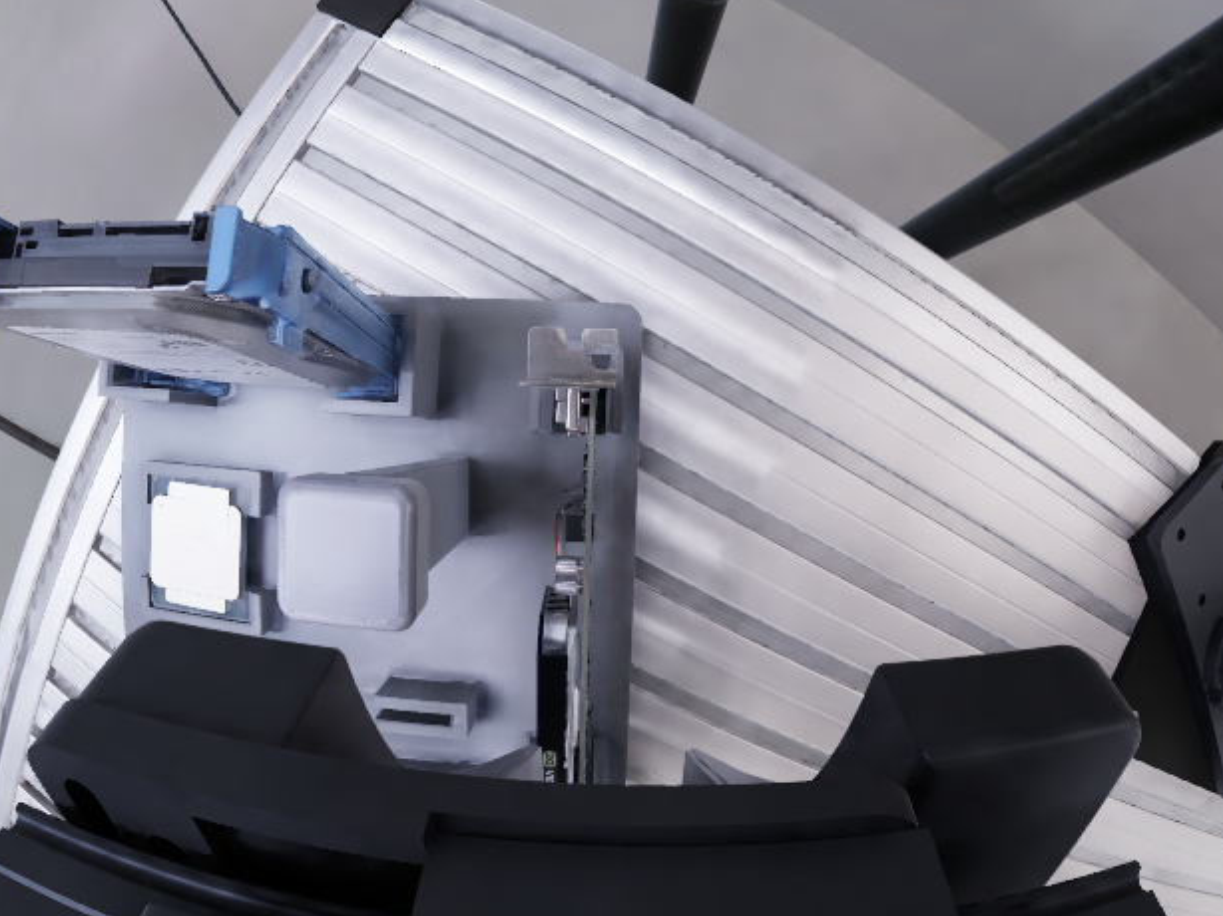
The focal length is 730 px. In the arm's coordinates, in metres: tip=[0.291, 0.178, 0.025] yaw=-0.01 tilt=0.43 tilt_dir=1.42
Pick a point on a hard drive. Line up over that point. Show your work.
Hard drive: at (136, 291)
Going straight down, the gripper lands at: (597, 622)
Gap right in the image ≈ -0.100 m
Gap up in the image ≈ 0.097 m
Image right, in the arm's axes = (cos(yaw), sin(yaw)) = (cos(-0.01), sin(-0.01)) = (1.000, -0.010)
Image up, in the arm's axes = (-sin(yaw), cos(yaw)) = (0.010, 1.000)
Move = gap right × image right + gap up × image up = -0.100 × (1.000, -0.010) + 0.097 × (0.010, 1.000) = (-0.099, 0.098) m
Goal = tip + move = (0.291, 0.178) + (-0.099, 0.098) = (0.192, 0.276) m
Distance to move = √((-0.099)² + 0.098²) = 0.139 m
Lined up before moving (within 0.02 m)? 0.139 ≥ 0.02, so no
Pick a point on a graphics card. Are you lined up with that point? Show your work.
Graphics card: at (558, 369)
Going straight down, the gripper lands at: (597, 622)
Gap right in the image ≈ -0.014 m
Gap up in the image ≈ 0.086 m
Image right, in the arm's axes = (cos(yaw), sin(yaw)) = (cos(-0.01), sin(-0.01)) = (1.000, -0.010)
Image up, in the arm's axes = (-sin(yaw), cos(yaw)) = (0.010, 1.000)
Move = gap right × image right + gap up × image up = -0.014 × (1.000, -0.010) + 0.086 × (0.010, 1.000) = (-0.013, 0.086) m
Goal = tip + move = (0.291, 0.178) + (-0.013, 0.086) = (0.278, 0.264) m
Distance to move = √((-0.013)² + 0.086²) = 0.087 m
Lined up (within 0.02 m)? 0.087 ≥ 0.02, so no
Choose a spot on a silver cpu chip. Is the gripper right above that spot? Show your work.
Silver cpu chip: at (212, 560)
Going straight down, the gripper lands at: (597, 622)
Gap right in the image ≈ -0.151 m
Gap up in the image ≈ 0.016 m
Image right, in the arm's axes = (cos(yaw), sin(yaw)) = (cos(-0.01), sin(-0.01)) = (1.000, -0.010)
Image up, in the arm's axes = (-sin(yaw), cos(yaw)) = (0.010, 1.000)
Move = gap right × image right + gap up × image up = -0.151 × (1.000, -0.010) + 0.016 × (0.010, 1.000) = (-0.151, 0.018) m
Goal = tip + move = (0.291, 0.178) + (-0.151, 0.018) = (0.140, 0.196) m
Distance to move = √((-0.151)² + 0.018²) = 0.152 m
Lined up (within 0.02 m)? 0.152 ≥ 0.02, so no
